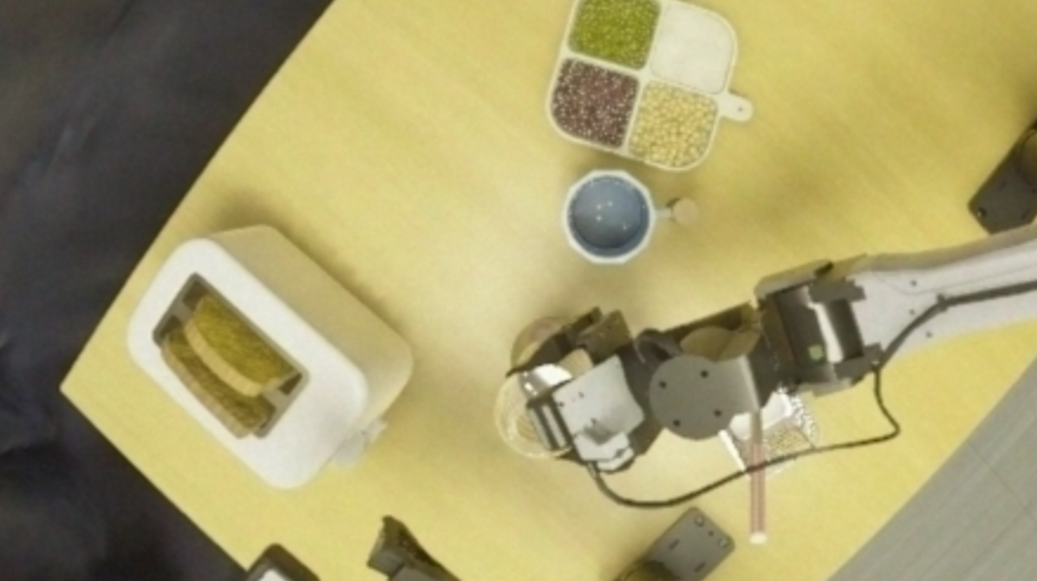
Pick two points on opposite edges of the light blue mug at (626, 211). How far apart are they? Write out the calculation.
True size ≈ 7.3 cm
Edge pixels: (603, 170), (645, 245)
Size in pixels = √((645 − 603)² + (245 − 170)²) = 86 px
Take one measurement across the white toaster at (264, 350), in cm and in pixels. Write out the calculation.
True size ≈ 24.8 cm
Edge pixels: (163, 262), (369, 441)
Size in pixels = √((369 − 163)² + (441 − 262)²) = 273 px
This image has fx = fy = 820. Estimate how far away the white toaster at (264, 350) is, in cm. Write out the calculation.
Depth = focal length × true size / size in pixels = 820 × 24.8 / 273 = 74.5 cm
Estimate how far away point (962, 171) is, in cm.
71.3
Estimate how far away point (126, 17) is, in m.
0.866
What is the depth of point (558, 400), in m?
0.540
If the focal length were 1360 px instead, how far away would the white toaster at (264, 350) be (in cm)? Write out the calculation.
Depth = focal length × true size / size in pixels = 1360 × 24.8 / 273 = 123.5 cm
